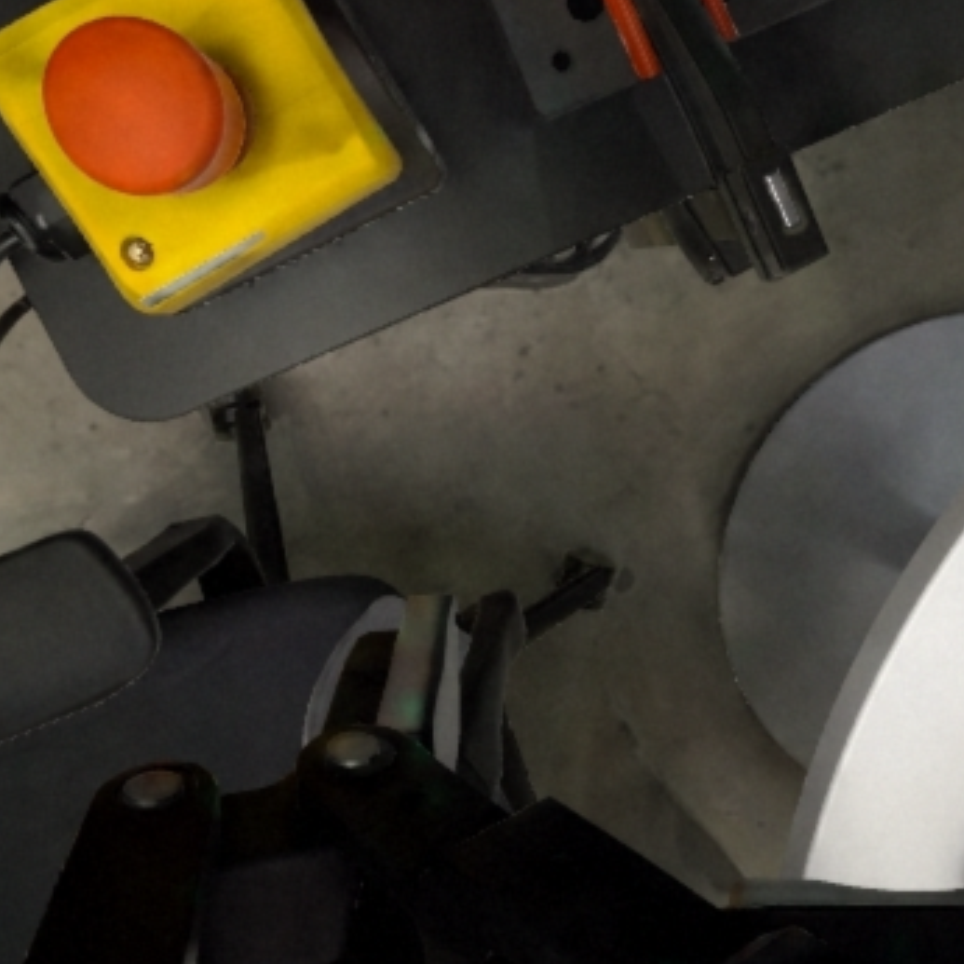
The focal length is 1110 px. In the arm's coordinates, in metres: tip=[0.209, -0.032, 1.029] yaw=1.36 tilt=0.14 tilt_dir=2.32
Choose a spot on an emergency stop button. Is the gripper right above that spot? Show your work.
Emergency stop button: at (166, 110)
Where the gripper would land: (477, 293)
Gap right in the picture: about -0.101 m
Gap up in the picture: about 0.083 m
Picture right, in the arm's axes = (cos(yaw), sin(yaw)) = (cos(1.36), sin(1.36)) = (0.209, 0.978)
Picture up, in the arm's axes = (-sin(yaw), cos(yaw)) = (-0.978, 0.209)
Move = gap right * picture right + gap up * picture up = -0.101 * (0.209, 0.978) + 0.083 * (-0.978, 0.209) = (-0.102, -0.081) m
Goal = tip + move = (0.209, -0.032) + (-0.102, -0.081) = (0.107, -0.113) m
Length of the move = sqrt((-0.102)^2 + (-0.081)^2) = 0.130 m
Lined up (within 0.02 m)? 0.130 >= 0.02, so no
